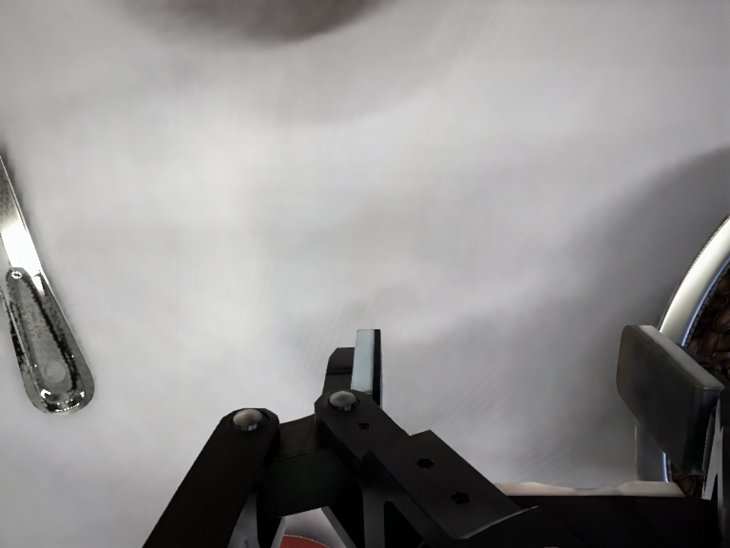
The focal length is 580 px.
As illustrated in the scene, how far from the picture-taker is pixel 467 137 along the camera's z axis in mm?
240

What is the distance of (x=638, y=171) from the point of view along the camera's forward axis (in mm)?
243

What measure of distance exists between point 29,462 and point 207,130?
0.164 metres

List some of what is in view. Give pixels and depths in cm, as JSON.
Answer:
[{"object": "large silver spoon", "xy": [28, 284], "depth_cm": 23.8}]

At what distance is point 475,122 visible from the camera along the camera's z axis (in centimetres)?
24.0

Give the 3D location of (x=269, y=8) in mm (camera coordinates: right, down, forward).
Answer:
(-39, -108, 233)

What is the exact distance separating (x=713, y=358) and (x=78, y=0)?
289 mm

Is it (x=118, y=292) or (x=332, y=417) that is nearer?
(x=332, y=417)

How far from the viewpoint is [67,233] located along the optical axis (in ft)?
0.792

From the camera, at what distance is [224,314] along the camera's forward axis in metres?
0.247

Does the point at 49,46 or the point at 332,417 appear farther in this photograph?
the point at 49,46

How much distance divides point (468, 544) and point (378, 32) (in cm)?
21.1

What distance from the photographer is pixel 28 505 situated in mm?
254

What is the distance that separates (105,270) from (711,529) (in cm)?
22.9

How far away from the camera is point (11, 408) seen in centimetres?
24.9

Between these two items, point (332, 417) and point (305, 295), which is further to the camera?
point (305, 295)

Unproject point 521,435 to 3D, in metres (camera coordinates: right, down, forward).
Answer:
(0.069, 0.071, 0.255)

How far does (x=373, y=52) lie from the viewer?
0.774ft
